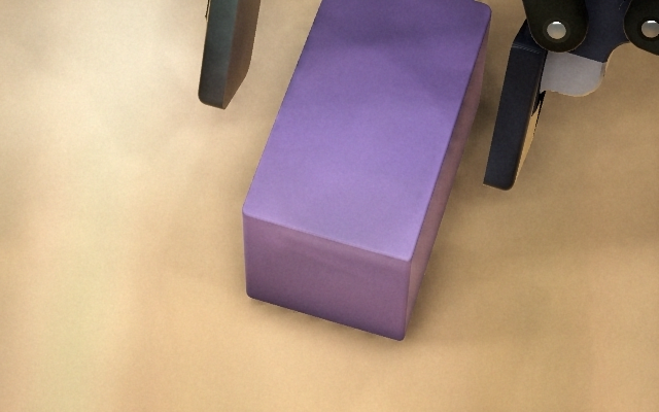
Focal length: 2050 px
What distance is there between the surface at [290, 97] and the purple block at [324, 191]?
Approx. 0.025 m
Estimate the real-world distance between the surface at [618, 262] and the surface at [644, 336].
Approx. 0.020 m
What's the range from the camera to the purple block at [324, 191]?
Approx. 0.444 m
